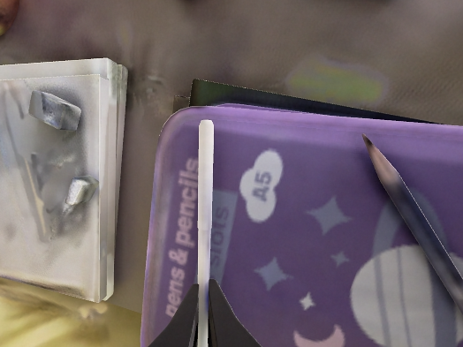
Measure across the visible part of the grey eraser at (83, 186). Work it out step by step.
Actual size: about 2.5 cm
Edges: (77, 204), (87, 175)
Size in the image = sqrt((87 - 77)^2 + (204 - 175)^2) = 31 px
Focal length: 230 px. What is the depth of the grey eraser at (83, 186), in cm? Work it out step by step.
Depth = focal length * actual size / size in the image = 230 * 2.5 / 31 = 18.5 cm
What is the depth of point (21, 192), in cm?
21.8
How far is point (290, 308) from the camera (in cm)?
12.2
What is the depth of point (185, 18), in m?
0.19
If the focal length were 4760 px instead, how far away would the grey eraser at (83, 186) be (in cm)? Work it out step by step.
Depth = focal length * actual size / size in the image = 4760 * 2.5 / 31 = 383.9 cm
